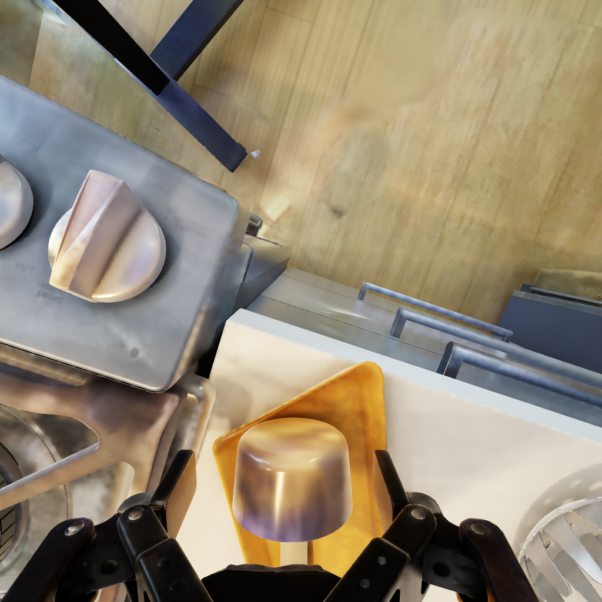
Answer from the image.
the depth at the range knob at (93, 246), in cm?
14.7 cm.
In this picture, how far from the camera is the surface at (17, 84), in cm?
19.3 cm.
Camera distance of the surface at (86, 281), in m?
0.153 m.
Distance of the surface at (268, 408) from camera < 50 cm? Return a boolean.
True
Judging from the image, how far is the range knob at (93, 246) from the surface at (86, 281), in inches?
0.7 in.
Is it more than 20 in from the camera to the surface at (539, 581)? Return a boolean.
False
